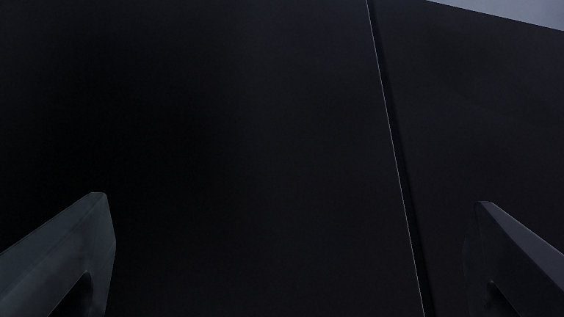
Aligning the TCP with the spot at x=3, y=208 requires a shift to the left.
The side of the gripper that the spot at x=19, y=71 is on is the left.
Relative to the end effector, the spot at x=69, y=93 falls on the left.
